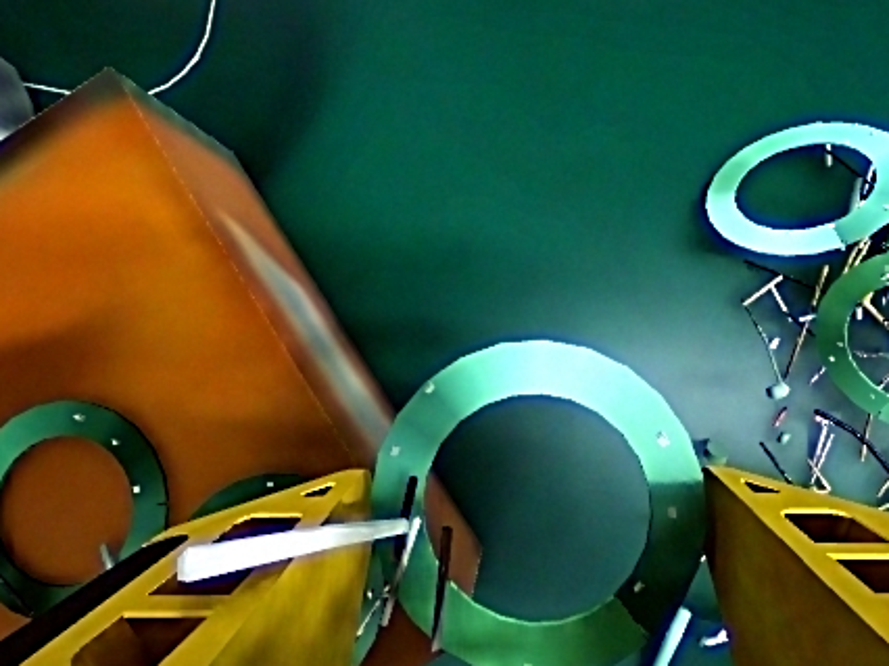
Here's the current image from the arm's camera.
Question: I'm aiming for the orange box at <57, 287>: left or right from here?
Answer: left

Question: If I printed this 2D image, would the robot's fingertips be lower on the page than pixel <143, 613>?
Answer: no

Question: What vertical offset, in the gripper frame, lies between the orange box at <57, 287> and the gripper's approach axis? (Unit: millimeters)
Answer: up 21 mm

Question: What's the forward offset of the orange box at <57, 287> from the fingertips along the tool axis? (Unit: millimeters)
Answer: 59 mm

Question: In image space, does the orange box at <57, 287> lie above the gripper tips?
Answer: yes

